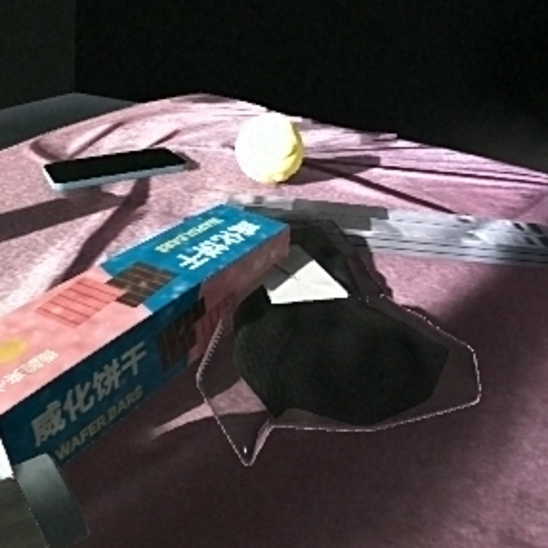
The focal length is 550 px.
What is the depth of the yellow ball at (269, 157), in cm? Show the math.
True size ≈ 6.6 cm
Edges: (269, 115), (269, 183)
Size in pixels = 183 − 115 = 68 px
Depth = focal length × true size / size in pixels = 550 × 6.6 / 68 = 53.4 cm
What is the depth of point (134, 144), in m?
0.630
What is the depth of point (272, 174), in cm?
52.1
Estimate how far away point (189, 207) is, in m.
0.475
